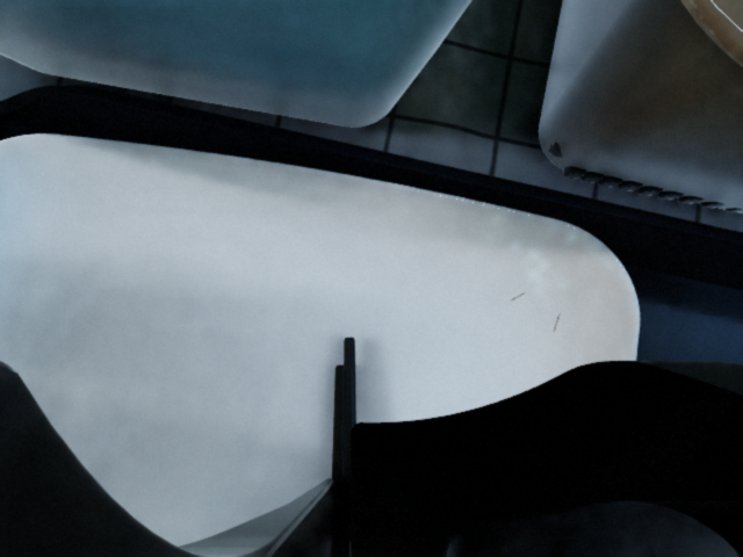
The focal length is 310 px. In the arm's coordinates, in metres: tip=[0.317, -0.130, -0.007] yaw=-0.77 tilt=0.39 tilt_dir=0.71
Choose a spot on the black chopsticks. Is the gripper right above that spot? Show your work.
Black chopsticks: pixel (338, 389)
Going straight down, the gripper lands at: (345, 479)
Gap right in the image ≈ -0.003 m
Gap up in the image ≈ 0.033 m
Image right, in the arm's axes = (cos(yaw), sin(yaw)) = (cos(-0.77), sin(-0.77)) = (0.718, -0.696)
Image up, in the arm's axes = (-sin(yaw), cos(yaw)) = (0.696, 0.718)
Move = gap right × image right + gap up × image up = -0.003 × (0.718, -0.696) + 0.033 × (0.696, 0.718) = (0.021, 0.026) m
Target = tip + move = (0.317, -0.130) + (0.021, 0.026) = (0.338, -0.104) m
Length of the move = √(0.021² + 0.026²) = 0.033 m
Lined up (within 0.02 m)? 0.033 ≥ 0.02, so no
